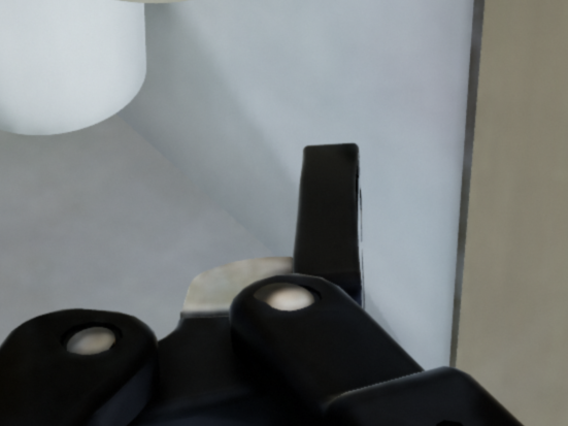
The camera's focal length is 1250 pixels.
Relative to the camera, the surface at (487, 162) sits at a depth of 11.5 inches.
Relative to the camera, the surface at (515, 313) sits at a depth of 12.3 inches.
Relative to the camera, the surface at (323, 328) sits at a depth of 4.5 inches.
Relative to the camera, the surface at (516, 378) sits at a depth of 12.9 inches.
